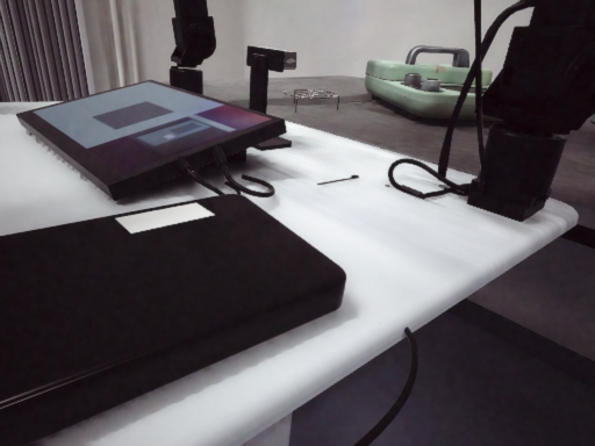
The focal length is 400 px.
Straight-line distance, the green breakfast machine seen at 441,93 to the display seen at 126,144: 56.3 cm.
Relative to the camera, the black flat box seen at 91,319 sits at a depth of 15.1 cm.
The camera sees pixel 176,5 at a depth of 71.5 cm.
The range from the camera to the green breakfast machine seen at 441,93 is 71.6 cm.
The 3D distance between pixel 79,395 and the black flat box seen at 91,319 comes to 3.1 cm.
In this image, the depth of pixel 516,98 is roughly 35.9 cm.
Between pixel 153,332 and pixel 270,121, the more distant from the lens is pixel 270,121.
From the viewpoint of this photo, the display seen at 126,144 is 35.9 cm away.
